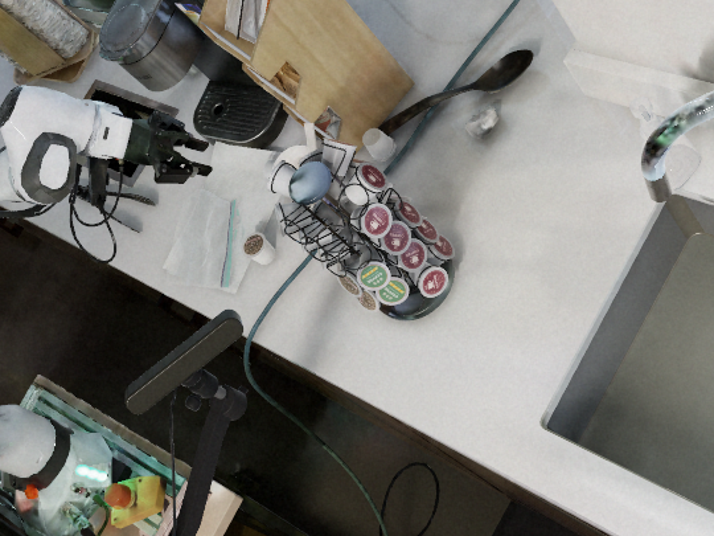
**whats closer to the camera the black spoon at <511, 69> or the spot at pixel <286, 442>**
the black spoon at <511, 69>

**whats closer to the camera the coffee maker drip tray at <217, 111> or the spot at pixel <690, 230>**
the spot at pixel <690, 230>

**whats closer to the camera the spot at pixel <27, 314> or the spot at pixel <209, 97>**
the spot at pixel <209, 97>

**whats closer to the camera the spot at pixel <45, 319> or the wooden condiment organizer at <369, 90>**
the wooden condiment organizer at <369, 90>

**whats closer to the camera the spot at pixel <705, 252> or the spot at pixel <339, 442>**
the spot at pixel <705, 252>

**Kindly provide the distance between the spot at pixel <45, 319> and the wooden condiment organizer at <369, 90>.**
approx. 1.91 meters

